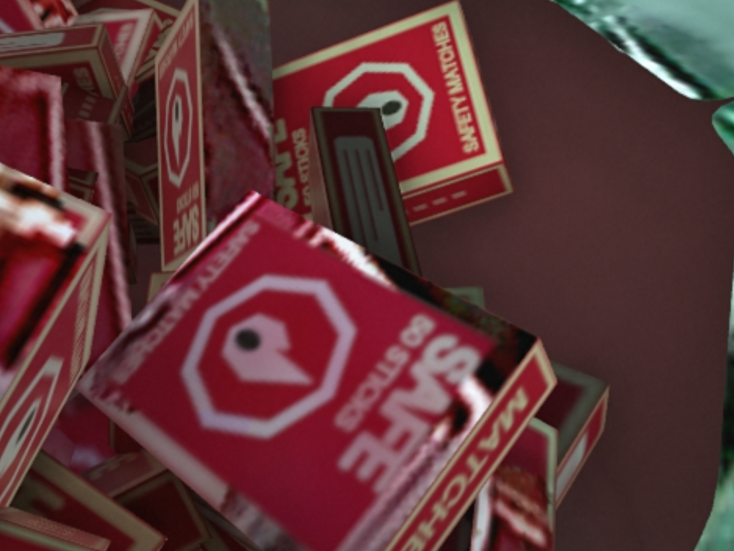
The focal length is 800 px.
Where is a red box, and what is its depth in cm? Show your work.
Position in the image: (371, 460)
Endpoints: (221, 514), (425, 278)
Apparent size = sqrt((425 - 221)^2 + (514 - 278)^2) = 312 px
Real size ≈ 5.7 cm
Depth = focal length * real size / apparent size = 800 * 5.7 / 312 = 14.6 cm
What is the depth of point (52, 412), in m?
0.15
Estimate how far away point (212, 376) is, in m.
0.16
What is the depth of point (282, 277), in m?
0.16
